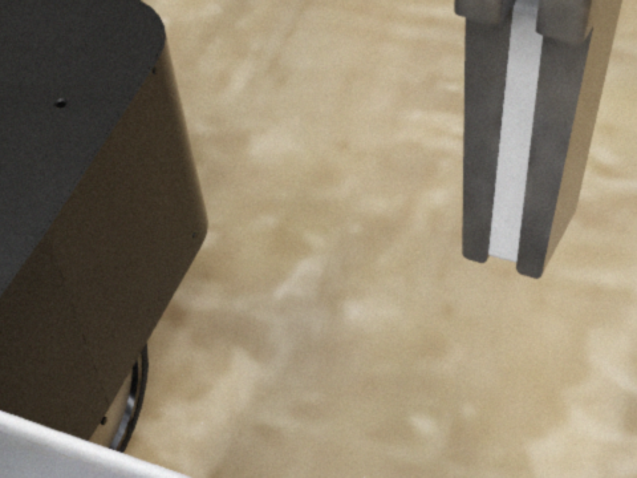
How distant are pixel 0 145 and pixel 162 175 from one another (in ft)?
0.613

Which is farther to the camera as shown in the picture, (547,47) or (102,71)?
(102,71)

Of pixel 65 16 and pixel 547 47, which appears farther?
pixel 65 16

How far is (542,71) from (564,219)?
3.6 centimetres

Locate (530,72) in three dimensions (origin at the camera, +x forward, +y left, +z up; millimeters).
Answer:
(228, -31, 25)

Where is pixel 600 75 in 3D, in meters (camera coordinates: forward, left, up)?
(0.239, -0.044, 0.025)

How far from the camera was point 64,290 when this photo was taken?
1.405 metres

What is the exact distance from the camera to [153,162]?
4.966 feet

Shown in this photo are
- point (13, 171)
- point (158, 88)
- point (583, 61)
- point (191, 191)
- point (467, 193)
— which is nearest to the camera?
point (583, 61)

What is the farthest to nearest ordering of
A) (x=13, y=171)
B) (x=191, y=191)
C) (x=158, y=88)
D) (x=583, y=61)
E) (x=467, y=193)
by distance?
(x=191, y=191)
(x=158, y=88)
(x=13, y=171)
(x=467, y=193)
(x=583, y=61)

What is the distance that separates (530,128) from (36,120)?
48.62 inches

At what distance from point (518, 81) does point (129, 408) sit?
1.456m

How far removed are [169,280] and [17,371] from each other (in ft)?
0.943

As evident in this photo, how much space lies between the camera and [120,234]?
1.484 metres

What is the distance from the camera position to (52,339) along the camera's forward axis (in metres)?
1.410

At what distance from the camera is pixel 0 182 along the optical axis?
54.55 inches

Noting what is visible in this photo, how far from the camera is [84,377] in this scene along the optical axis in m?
1.492

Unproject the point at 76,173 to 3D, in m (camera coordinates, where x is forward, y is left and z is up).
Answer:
(1.384, 0.216, 0.059)

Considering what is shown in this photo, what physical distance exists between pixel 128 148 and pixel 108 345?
20.5cm

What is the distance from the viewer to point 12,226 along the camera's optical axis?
1.352 meters

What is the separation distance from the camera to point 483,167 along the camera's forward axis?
0.793ft

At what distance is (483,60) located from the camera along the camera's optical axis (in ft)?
0.754
